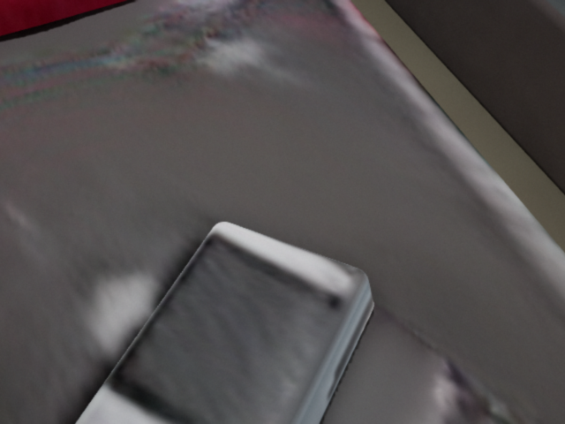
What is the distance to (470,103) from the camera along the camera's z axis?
4.250ft

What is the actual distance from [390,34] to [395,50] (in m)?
0.04

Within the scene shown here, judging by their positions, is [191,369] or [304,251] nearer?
[191,369]

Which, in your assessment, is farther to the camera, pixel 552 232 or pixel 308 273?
pixel 552 232

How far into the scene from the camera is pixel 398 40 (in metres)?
1.39

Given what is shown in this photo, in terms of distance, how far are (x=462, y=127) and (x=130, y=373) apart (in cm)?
113.5

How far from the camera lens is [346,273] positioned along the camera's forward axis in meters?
0.21

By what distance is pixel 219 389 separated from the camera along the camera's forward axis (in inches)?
7.16

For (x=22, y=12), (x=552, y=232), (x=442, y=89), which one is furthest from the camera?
(x=442, y=89)

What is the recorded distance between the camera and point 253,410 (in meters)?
0.18

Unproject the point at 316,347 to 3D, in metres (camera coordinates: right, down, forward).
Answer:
(0.008, 0.033, 0.192)

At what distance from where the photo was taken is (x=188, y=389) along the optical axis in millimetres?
181

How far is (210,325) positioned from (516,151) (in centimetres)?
111.1

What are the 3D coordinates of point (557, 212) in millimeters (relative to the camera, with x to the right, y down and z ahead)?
(396, 1, 1156)

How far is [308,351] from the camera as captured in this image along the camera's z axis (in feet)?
0.63

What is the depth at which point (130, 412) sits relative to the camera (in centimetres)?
17.6

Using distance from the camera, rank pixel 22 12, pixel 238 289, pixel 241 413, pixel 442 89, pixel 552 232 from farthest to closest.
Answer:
pixel 442 89
pixel 552 232
pixel 22 12
pixel 238 289
pixel 241 413

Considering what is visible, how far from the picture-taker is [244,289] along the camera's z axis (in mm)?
201

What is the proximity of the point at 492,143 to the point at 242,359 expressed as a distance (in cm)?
111.2

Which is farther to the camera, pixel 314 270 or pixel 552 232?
pixel 552 232

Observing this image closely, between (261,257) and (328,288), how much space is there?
0.02m

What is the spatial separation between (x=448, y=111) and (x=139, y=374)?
1155 millimetres

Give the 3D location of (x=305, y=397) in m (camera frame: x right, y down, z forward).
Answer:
(0.005, 0.043, 0.185)
